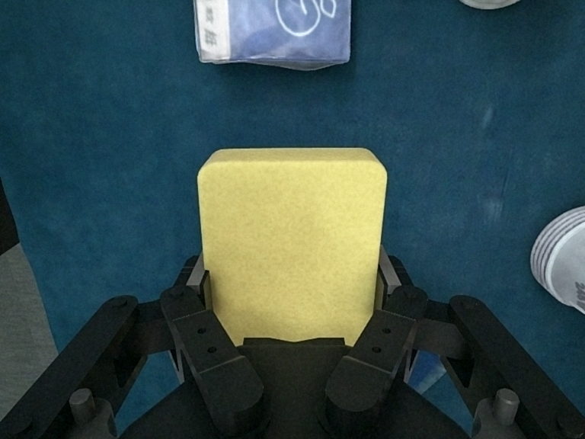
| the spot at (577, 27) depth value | 0.227 m |
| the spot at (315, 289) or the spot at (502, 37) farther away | the spot at (502, 37) |
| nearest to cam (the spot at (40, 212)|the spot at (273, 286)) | the spot at (273, 286) |
